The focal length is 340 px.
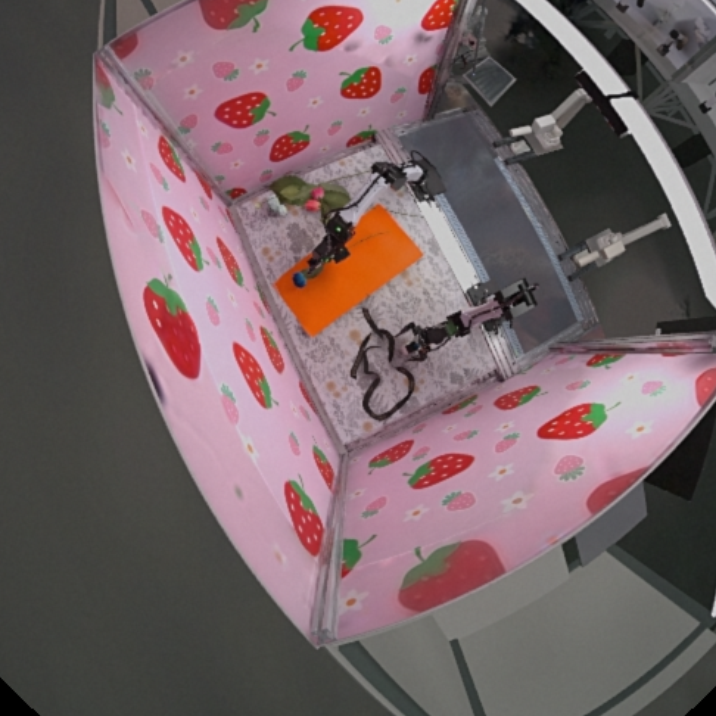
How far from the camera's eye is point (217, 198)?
1.23m

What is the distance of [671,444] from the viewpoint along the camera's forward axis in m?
0.41

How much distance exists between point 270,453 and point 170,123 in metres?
0.98

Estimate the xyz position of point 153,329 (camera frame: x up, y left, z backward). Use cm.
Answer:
(3.9, 30.4, -44.7)

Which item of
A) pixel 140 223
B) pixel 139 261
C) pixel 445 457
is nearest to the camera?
pixel 139 261

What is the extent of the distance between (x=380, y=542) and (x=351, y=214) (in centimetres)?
89.7

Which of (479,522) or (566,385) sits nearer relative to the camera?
(479,522)

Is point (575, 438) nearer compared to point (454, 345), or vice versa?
point (575, 438)

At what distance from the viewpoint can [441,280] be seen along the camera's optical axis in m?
1.33

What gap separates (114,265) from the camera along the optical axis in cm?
38.8

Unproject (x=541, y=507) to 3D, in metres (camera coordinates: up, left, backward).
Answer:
(-0.266, -0.318, -0.501)

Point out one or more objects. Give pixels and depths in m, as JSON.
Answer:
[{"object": "black ribbon", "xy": [363, 354], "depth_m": 1.336}, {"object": "white fake flower", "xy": [296, 193], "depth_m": 1.277}]

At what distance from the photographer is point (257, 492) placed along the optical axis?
540mm

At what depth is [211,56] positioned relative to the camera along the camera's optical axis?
58.5 centimetres

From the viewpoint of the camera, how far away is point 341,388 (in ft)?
4.39

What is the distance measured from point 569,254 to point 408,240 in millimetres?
761

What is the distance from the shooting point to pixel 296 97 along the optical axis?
899mm

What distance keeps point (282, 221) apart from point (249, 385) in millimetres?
844
